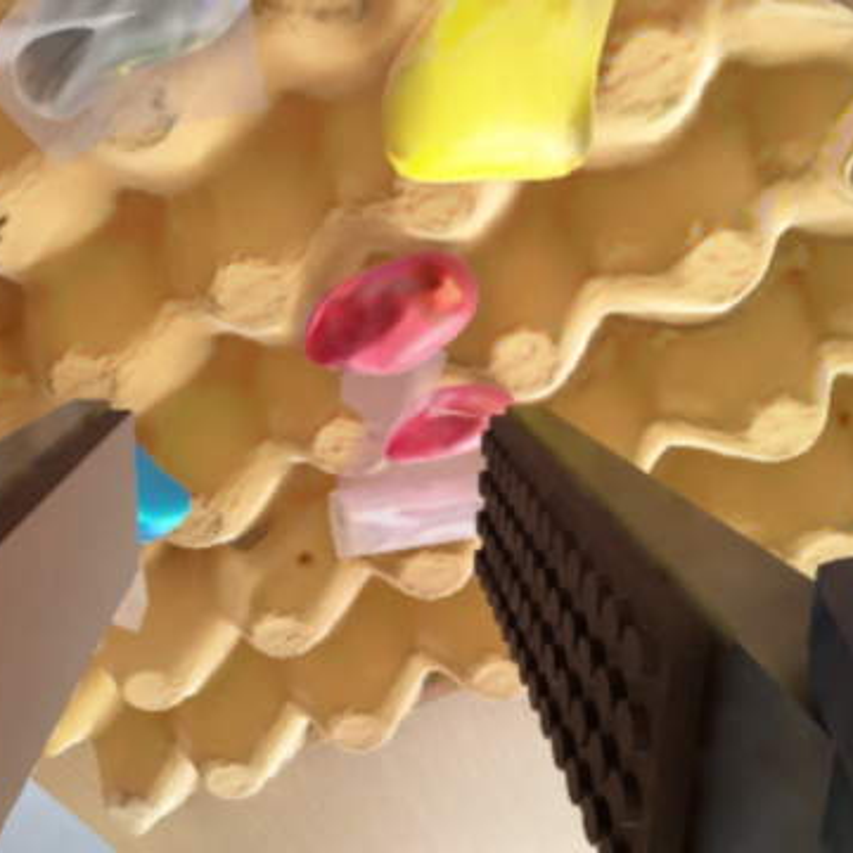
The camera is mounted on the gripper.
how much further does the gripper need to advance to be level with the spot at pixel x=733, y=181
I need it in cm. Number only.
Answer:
11.7
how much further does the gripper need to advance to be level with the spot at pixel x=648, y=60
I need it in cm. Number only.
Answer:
9.6
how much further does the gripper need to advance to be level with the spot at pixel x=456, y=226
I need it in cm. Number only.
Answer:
10.7
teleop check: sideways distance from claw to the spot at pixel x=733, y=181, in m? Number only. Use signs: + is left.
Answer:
-0.100
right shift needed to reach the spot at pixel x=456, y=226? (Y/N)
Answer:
Y
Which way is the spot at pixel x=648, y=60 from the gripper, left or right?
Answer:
right
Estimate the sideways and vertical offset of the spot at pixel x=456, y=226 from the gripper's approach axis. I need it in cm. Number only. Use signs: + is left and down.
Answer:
-3.2, -3.0
